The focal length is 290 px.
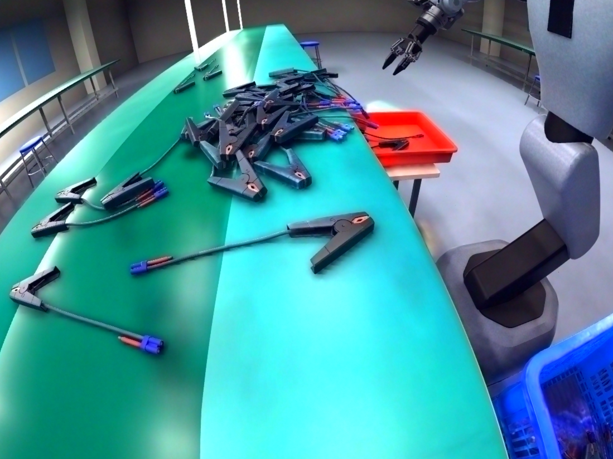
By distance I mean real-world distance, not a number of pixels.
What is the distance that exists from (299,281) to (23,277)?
0.545 metres

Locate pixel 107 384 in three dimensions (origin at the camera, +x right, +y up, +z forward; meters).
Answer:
(-0.235, -0.190, 0.259)

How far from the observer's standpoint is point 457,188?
170.4 centimetres

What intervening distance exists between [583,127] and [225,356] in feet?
2.312

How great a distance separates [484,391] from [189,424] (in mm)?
308

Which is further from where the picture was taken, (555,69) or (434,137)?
(434,137)

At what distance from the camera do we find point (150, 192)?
0.532m

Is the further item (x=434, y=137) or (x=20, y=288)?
(x=434, y=137)

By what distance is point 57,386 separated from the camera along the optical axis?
24.3 cm

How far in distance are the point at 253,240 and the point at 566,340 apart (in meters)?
0.506

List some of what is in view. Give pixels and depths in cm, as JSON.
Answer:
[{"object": "battery clamp", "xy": [23, 288], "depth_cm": 33.2}, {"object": "blue plastic crate", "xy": [513, 409], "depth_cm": 31.1}, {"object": "black cable clamp", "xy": [67, 193], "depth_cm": 53.7}]

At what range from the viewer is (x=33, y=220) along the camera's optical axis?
0.506 metres

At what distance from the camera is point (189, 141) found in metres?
0.700

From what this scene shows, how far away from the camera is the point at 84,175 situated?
0.639 m

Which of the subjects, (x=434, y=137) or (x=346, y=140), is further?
(x=434, y=137)

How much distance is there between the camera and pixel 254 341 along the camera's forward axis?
30.9 cm

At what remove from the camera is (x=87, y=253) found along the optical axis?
1.378 ft

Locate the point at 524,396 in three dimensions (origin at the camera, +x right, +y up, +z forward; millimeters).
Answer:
(287, -223, 265)
